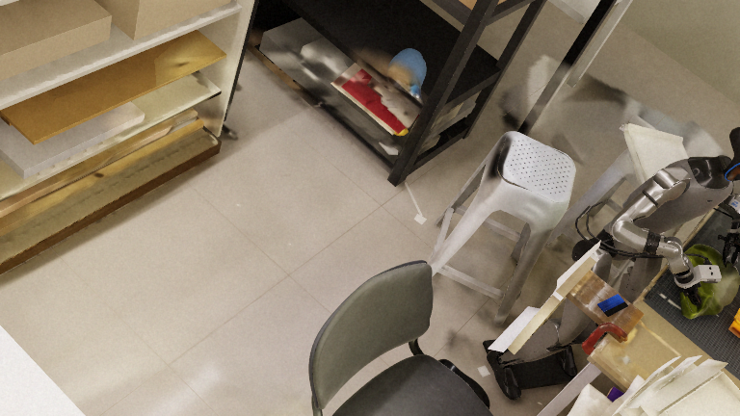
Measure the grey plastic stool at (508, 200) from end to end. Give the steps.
Physical span ~ 60.8 cm
Edges: (463, 284), (540, 142)
Span in pixels = sqrt((540 - 463)**2 + (284 - 142)**2) = 162 px
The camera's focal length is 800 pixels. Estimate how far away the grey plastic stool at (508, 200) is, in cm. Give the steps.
Distance = focal length * physical span / span in pixels = 800 * 60.8 / 162 = 300.2 cm
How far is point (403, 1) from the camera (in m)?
3.67
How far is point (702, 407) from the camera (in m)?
1.88
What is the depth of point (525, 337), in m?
2.36
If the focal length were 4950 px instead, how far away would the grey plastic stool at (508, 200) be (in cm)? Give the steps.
Distance = focal length * physical span / span in pixels = 4950 * 60.8 / 162 = 1857.8 cm
